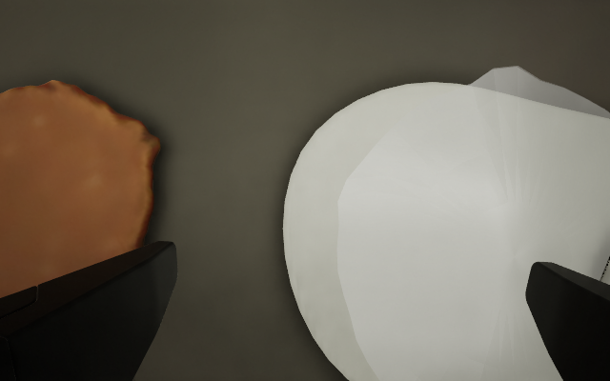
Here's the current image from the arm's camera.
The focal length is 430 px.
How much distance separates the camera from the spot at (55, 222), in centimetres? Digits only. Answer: 17.0
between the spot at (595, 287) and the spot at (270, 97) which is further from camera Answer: spot at (270, 97)
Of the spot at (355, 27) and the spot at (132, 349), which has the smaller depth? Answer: spot at (132, 349)
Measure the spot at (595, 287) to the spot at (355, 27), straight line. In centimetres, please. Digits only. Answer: 13.3
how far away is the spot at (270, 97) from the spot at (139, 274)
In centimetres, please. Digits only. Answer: 10.9
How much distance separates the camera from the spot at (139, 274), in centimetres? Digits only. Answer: 8.7
